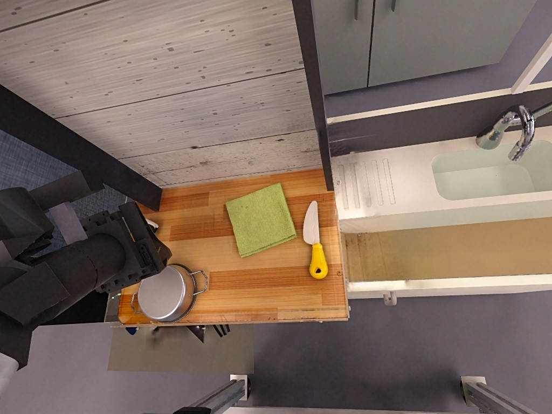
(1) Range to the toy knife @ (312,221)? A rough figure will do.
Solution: 47 cm.
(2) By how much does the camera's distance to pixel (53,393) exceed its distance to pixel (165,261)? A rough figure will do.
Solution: 62 cm.
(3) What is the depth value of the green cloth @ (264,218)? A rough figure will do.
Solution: 50 cm.
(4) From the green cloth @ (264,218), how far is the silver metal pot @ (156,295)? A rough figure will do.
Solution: 22 cm.
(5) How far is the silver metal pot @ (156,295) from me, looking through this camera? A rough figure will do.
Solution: 47 cm.
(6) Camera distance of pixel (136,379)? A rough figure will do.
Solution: 99 cm.
